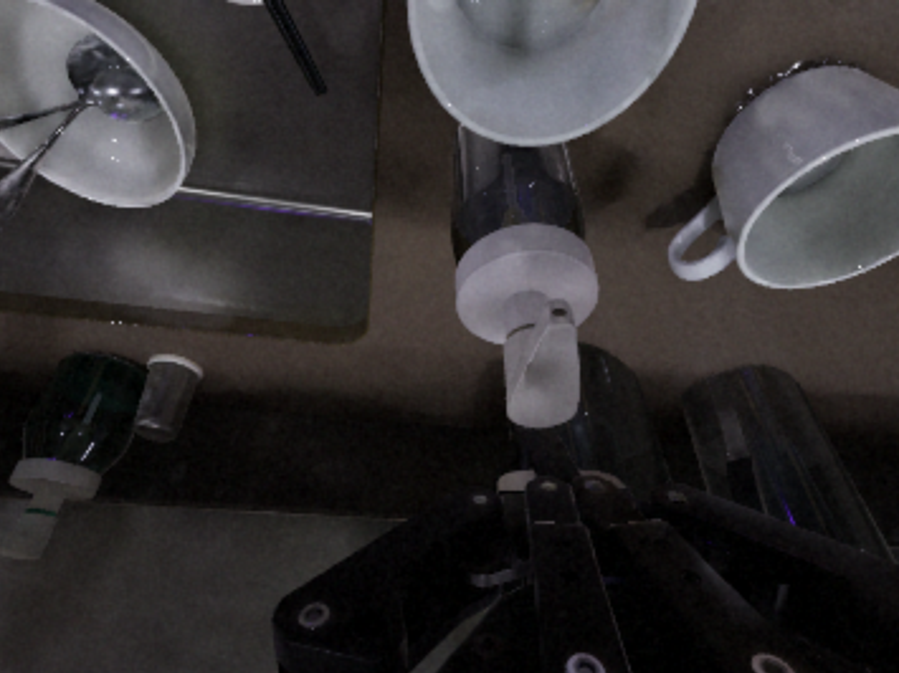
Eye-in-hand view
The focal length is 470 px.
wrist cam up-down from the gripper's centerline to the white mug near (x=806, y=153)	up 10.9 centimeters
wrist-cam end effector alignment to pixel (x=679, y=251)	right 9.7 centimeters; up 6.8 centimeters
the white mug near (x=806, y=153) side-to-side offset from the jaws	right 11.6 centimeters
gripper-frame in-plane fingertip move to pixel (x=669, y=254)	right 8.9 centimeters; up 6.7 centimeters
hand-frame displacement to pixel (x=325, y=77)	left 13.7 centimeters; up 20.8 centimeters; forward 30.0 centimeters
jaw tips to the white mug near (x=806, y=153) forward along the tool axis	5.9 centimeters
